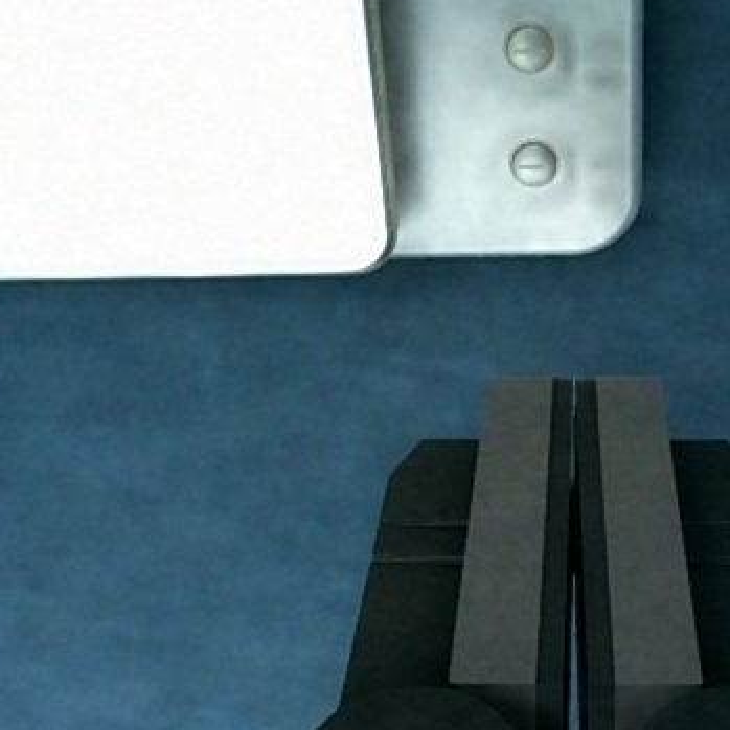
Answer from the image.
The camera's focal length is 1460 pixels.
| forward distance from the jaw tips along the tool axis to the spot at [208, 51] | 4 centimetres |
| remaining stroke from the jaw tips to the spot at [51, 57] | 4 centimetres |
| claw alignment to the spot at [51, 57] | Left: 5 centimetres, then up: 2 centimetres |
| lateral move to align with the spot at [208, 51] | Left: 3 centimetres |
